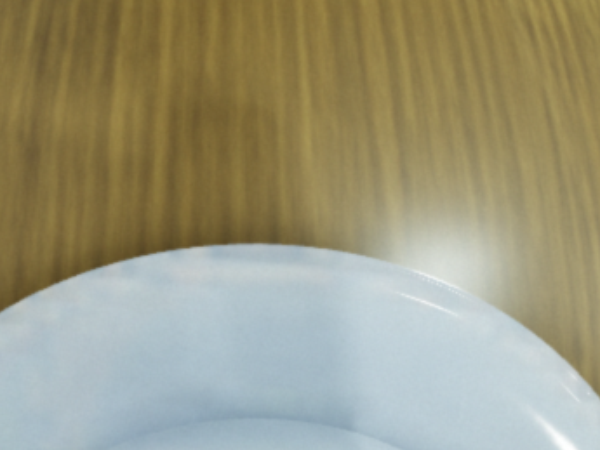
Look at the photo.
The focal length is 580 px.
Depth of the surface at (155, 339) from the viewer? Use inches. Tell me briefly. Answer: 3.7 inches or so.
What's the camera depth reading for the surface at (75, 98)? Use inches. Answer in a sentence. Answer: Its depth is about 4.6 inches.
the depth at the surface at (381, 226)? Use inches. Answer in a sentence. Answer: The camera is 4.5 inches from the surface at (381, 226).
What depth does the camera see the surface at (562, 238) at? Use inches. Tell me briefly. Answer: Roughly 4.7 inches.
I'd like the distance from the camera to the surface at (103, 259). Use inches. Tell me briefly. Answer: 4.2 inches or so.
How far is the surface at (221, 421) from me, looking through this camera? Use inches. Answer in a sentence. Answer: I'd estimate 3.9 inches.
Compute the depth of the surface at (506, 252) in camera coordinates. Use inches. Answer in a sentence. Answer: The camera is 4.6 inches from the surface at (506, 252).
